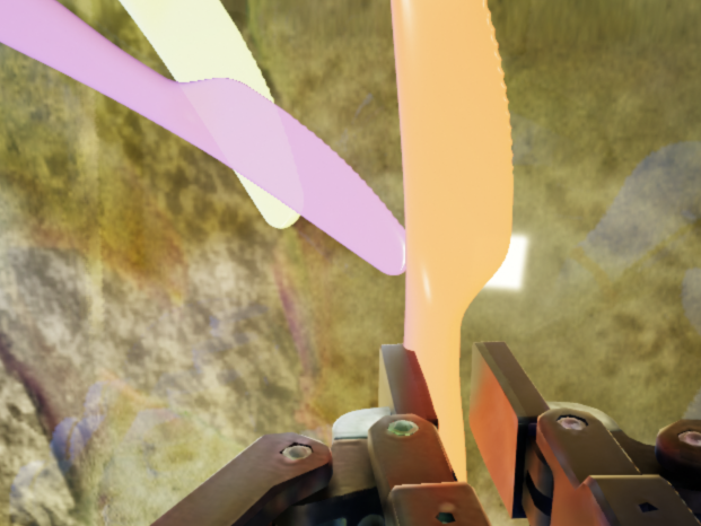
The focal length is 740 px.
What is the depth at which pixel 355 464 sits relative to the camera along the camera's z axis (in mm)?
124

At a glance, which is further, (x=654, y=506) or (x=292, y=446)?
(x=292, y=446)

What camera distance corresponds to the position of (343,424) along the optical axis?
0.137 m

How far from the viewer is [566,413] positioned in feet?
0.424

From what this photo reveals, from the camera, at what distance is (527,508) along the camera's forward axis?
13.4cm

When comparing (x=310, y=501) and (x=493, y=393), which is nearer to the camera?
(x=310, y=501)

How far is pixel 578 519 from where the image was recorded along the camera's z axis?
0.351 ft

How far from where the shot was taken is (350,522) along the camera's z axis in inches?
4.66

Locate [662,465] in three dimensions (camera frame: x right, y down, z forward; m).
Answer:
(0.050, 0.033, 0.121)

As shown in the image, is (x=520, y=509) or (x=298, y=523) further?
(x=520, y=509)

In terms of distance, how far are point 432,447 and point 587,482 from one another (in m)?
0.025

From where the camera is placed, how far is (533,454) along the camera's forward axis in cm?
13.0

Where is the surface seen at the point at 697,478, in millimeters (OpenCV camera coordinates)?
(54, 34, 117)

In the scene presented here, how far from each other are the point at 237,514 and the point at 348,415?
0.138 ft

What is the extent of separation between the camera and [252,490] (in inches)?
4.22

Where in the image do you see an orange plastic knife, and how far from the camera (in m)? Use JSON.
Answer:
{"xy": [473, 246], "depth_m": 0.153}
